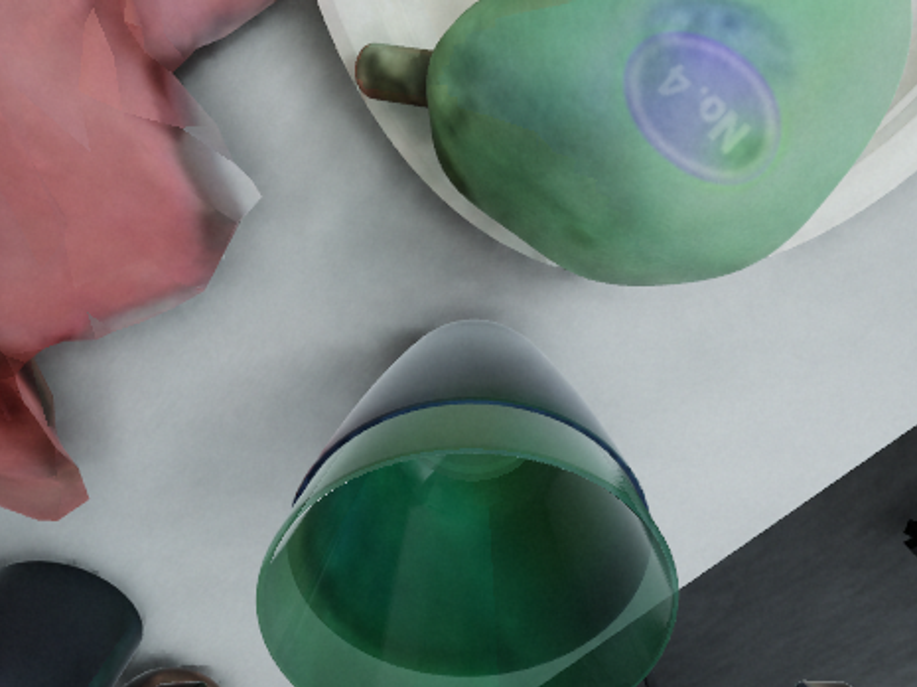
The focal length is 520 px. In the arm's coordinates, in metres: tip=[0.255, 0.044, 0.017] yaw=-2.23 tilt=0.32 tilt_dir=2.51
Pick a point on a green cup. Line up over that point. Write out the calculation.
Green cup: pixel (430, 549)
Spot straight below the gripper: (489, 429)
Gap right in the picture ~ -0.018 m
Gap up in the picture ~ -0.026 m
Picture right, in the arm's axes = (cos(yaw), sin(yaw)) = (cos(-2.23), sin(-2.23)) = (-0.612, -0.790)
Picture up, in the arm's axes = (-sin(yaw), cos(yaw)) = (0.790, -0.612)
Move = gap right * picture right + gap up * picture up = -0.018 * (-0.612, -0.790) + (-0.026) * (0.790, -0.612) = (-0.010, 0.030) m
New position = tip + move = (0.255, 0.044) + (-0.010, 0.030) = (0.245, 0.074) m
Length of the move = sqrt((-0.010)**2 + 0.030**2) = 0.032 m
Already lined up (within 0.02 m)? 0.032 >= 0.02, so no
